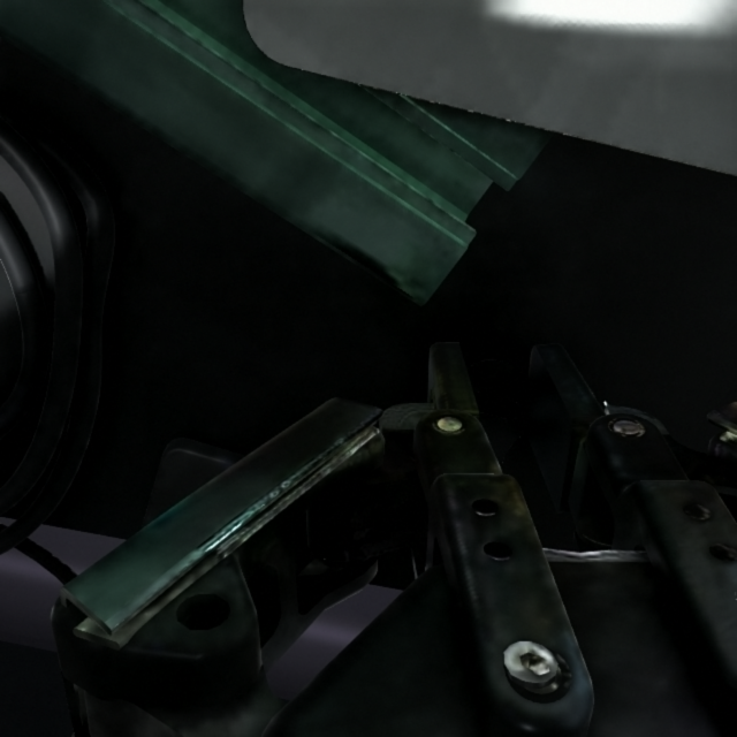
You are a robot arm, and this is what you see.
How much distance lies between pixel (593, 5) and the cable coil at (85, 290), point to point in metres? They're about 0.122 meters apart.
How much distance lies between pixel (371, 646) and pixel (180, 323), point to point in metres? They're about 0.114 meters apart.
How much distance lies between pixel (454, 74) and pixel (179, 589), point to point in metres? They're about 0.074 meters apart.
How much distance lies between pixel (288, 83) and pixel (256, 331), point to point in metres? They're about 0.074 meters apart.
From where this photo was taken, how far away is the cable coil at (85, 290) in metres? I'd estimate 0.170 meters.
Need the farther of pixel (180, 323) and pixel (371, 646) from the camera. Farther: pixel (180, 323)
